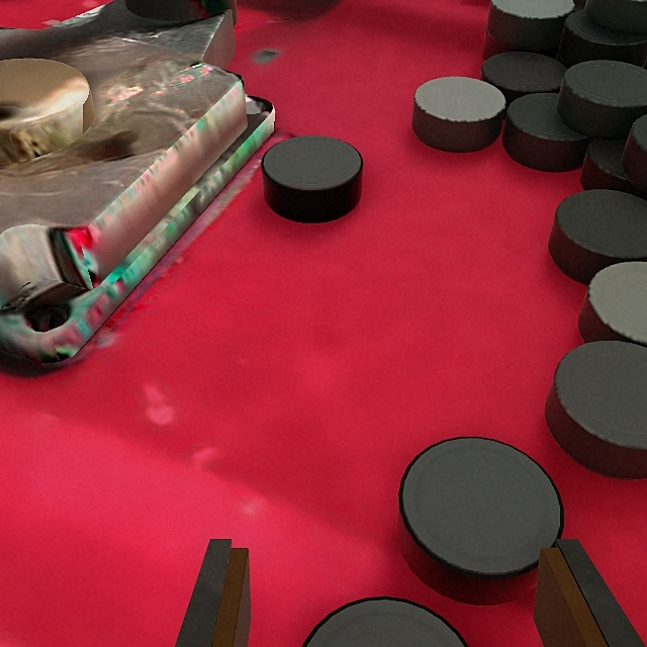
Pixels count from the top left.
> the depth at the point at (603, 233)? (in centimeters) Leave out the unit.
22.9
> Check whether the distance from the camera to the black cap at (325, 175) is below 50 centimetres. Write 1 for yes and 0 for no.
1
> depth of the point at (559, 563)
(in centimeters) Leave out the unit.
12.5
